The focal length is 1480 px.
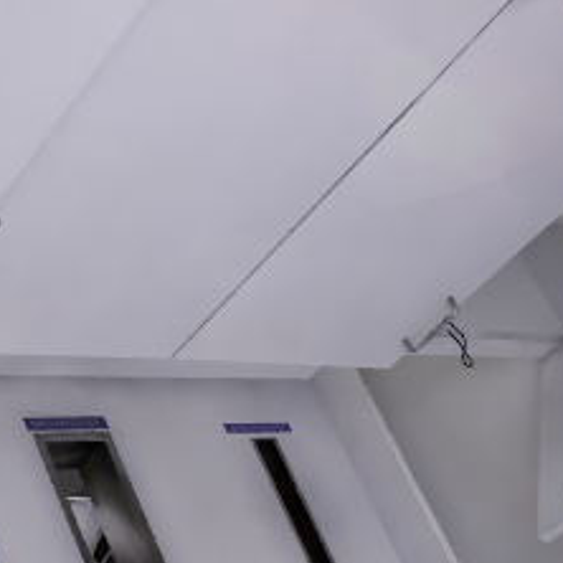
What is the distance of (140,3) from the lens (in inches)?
53.32

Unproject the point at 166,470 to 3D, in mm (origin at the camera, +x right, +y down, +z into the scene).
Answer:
(-201, 329, 2560)

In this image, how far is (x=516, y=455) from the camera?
8.768ft

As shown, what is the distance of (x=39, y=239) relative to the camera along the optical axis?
1614 millimetres

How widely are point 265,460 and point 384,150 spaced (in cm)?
116.7

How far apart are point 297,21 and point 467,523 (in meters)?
1.463

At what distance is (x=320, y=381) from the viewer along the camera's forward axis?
297.4 centimetres

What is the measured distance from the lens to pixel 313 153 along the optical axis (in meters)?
1.708

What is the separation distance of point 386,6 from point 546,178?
0.530m

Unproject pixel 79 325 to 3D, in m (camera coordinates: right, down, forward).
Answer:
(-0.247, 0.054, 1.803)

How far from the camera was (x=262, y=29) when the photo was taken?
1483 mm

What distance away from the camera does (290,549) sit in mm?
2631

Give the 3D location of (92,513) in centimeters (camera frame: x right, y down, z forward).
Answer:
(-33.5, 41.1, 259.1)

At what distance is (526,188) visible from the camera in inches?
78.30

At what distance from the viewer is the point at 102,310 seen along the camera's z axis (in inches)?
70.71
